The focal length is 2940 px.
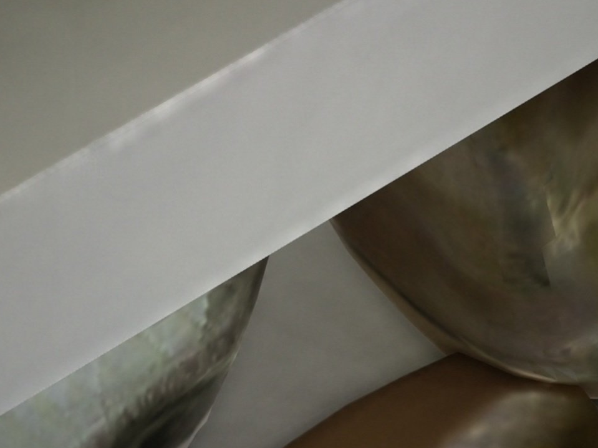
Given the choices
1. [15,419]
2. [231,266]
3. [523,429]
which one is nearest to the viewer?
[231,266]

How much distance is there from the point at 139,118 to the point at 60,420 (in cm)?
20.0

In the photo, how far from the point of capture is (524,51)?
41.4cm

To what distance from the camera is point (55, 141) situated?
1.223ft

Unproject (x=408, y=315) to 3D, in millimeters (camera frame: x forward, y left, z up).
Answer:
(623, -23, -19)

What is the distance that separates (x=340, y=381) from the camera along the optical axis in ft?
2.121

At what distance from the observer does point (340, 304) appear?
2.168 feet

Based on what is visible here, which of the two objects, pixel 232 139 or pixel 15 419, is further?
pixel 15 419

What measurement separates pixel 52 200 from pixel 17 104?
0.014m

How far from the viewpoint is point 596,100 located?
0.566m

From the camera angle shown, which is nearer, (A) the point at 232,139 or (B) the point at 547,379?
(A) the point at 232,139

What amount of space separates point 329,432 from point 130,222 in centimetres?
22.6

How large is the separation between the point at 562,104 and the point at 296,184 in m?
0.160

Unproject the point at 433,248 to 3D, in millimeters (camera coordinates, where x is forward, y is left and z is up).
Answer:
(590, -27, -5)

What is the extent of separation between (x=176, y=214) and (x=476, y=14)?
1.99 inches

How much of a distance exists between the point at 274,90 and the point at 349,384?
0.868ft

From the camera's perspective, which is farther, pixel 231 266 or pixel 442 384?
pixel 442 384

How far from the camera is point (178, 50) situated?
381 mm

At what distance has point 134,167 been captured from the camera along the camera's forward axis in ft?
1.244

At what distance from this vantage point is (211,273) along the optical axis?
0.402m

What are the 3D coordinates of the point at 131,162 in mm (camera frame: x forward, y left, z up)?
(378, 21, 8)

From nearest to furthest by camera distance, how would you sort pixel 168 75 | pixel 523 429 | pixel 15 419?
1. pixel 168 75
2. pixel 15 419
3. pixel 523 429

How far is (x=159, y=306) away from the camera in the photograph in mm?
400
